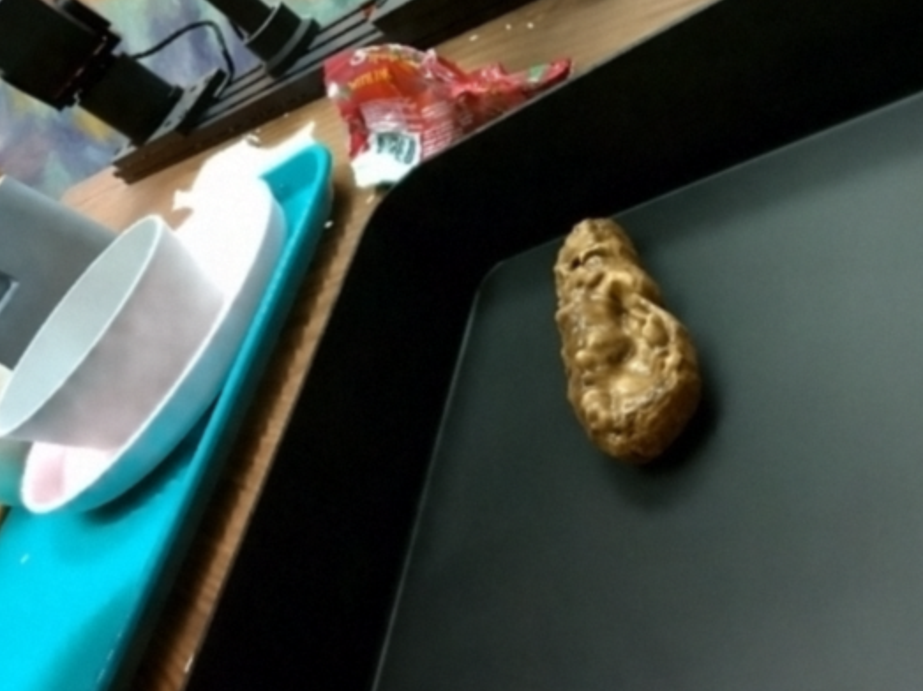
To pick up the brown food waste at pixel column 625, row 413, how wide is it across? Round it. Reply in plain English.
Looks like 3 centimeters.
